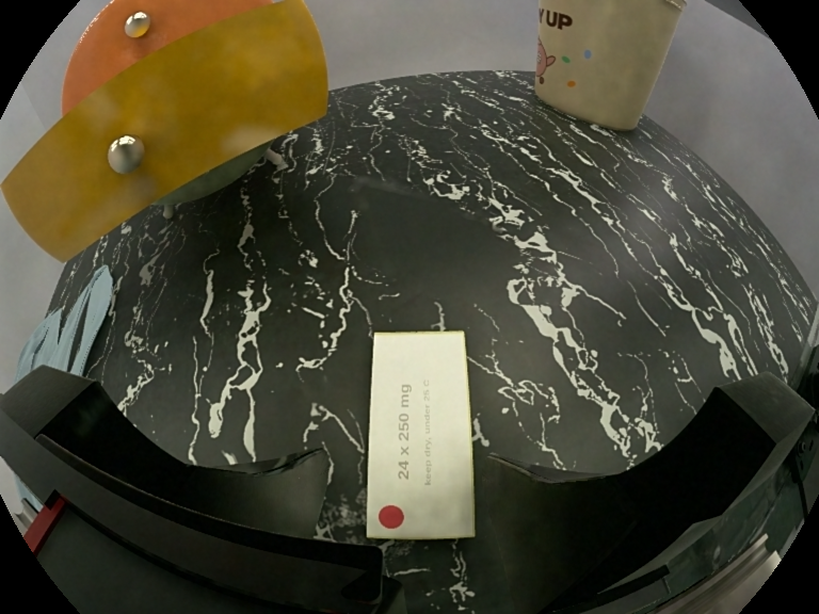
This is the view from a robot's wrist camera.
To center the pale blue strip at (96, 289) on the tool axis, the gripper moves thirty-six centimetres left and three centimetres up.
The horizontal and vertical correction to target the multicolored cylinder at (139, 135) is fourteen centimetres left and fifteen centimetres up.
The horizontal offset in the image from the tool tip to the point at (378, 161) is three centimetres left.
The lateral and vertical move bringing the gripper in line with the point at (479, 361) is four centimetres right and zero centimetres up.
